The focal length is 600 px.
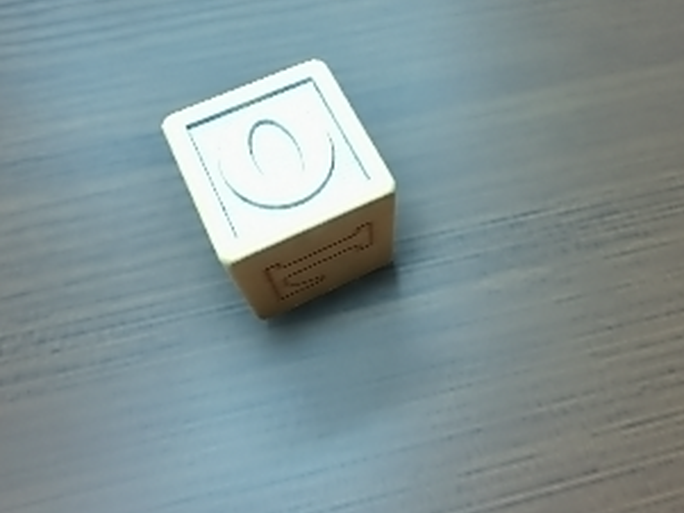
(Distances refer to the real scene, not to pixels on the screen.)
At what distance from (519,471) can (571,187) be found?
0.199 feet

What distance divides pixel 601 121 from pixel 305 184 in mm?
77

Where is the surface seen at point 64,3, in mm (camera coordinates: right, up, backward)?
(-68, 63, -155)

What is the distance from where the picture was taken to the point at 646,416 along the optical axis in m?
0.106

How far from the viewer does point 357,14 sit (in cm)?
14.8

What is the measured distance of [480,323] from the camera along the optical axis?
0.115 metres

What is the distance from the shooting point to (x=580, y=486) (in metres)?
0.103

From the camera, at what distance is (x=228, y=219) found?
3.71 inches

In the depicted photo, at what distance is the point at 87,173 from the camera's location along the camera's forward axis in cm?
13.5

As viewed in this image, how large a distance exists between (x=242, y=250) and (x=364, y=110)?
6.0 centimetres

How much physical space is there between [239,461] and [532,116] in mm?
96

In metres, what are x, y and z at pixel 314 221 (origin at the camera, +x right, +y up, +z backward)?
(-0.004, 0.005, -0.093)

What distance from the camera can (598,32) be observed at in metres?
0.142

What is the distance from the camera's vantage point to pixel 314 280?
11.1cm

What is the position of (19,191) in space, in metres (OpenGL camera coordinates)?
(-0.068, 0.014, -0.134)

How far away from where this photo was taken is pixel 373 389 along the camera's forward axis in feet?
0.367
